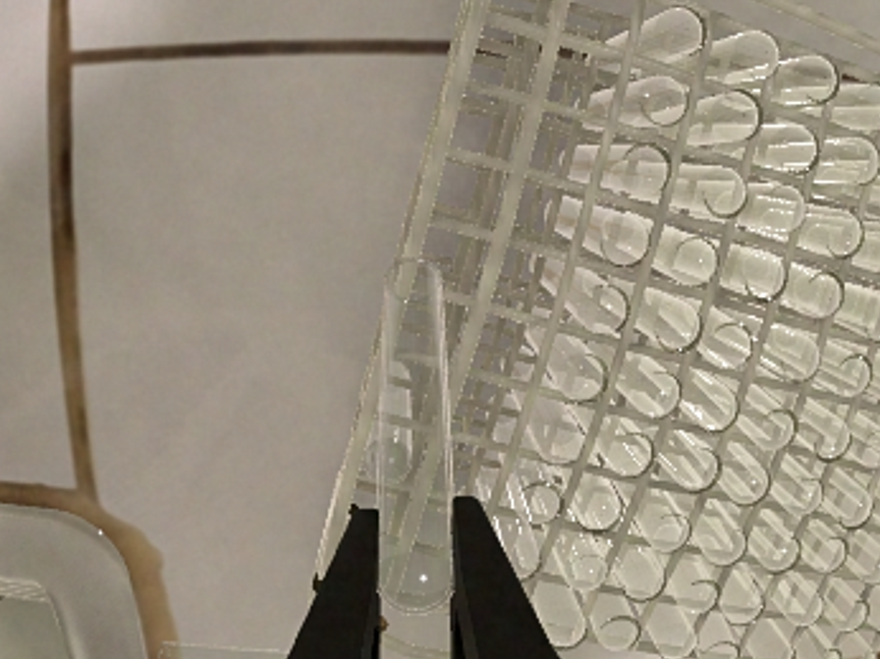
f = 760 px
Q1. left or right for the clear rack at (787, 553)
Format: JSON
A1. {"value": "right"}

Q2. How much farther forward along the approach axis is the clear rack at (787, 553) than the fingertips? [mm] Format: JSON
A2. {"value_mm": 35}

